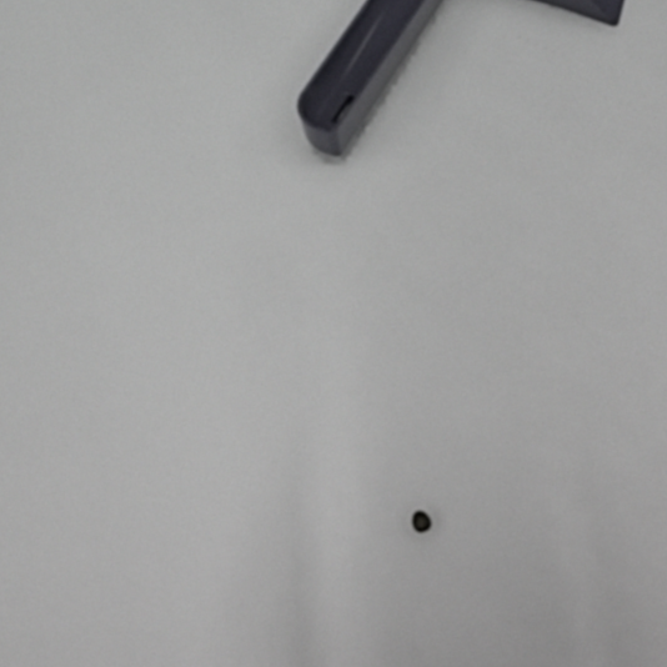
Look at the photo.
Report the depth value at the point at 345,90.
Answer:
46.1 centimeters.
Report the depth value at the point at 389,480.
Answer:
38.6 centimeters.
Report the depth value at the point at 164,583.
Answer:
37.7 centimeters.
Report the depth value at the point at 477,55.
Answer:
47.7 centimeters.
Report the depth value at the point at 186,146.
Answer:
46.9 centimeters.
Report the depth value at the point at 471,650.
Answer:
35.5 centimeters.
